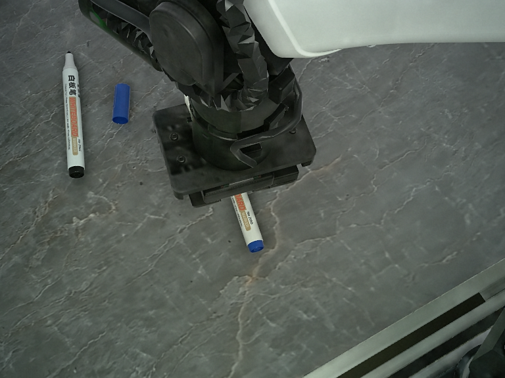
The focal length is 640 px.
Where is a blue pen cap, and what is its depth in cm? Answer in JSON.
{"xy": [121, 111], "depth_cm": 55.3}
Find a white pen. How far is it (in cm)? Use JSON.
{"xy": [248, 233], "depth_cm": 51.3}
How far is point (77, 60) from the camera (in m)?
0.59
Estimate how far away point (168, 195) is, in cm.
53.7
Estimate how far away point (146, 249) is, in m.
0.52
